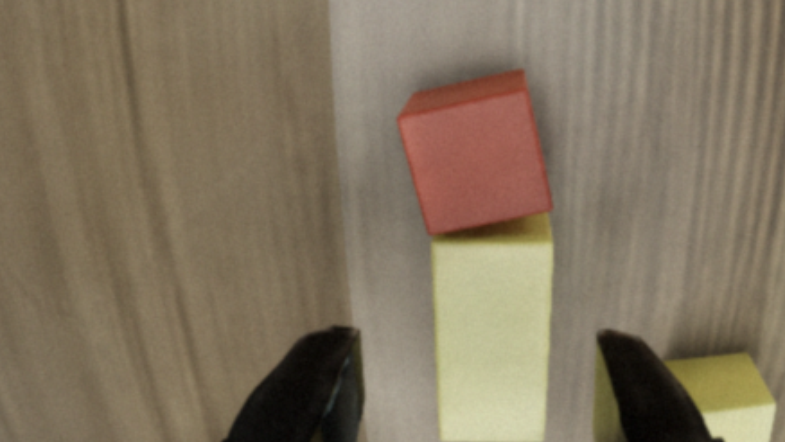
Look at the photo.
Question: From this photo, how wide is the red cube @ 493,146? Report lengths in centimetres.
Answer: 2.9 cm

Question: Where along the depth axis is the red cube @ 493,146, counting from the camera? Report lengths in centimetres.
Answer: 14.9 cm

